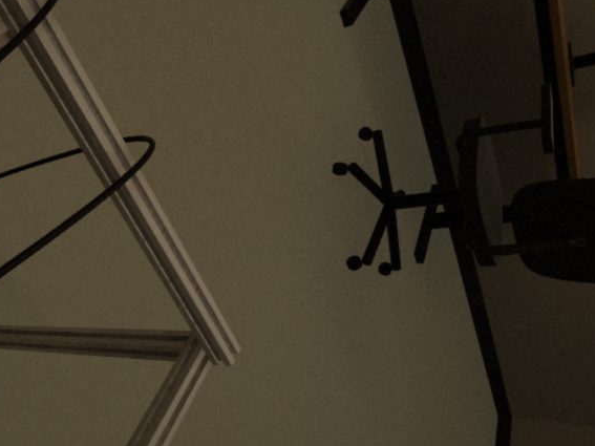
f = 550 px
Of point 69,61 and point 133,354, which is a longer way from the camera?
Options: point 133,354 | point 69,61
point 133,354

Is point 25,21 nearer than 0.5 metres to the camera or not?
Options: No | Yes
Yes

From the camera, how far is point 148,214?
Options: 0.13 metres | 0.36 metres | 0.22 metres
0.36 metres

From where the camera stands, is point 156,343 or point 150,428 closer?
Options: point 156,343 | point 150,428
point 150,428

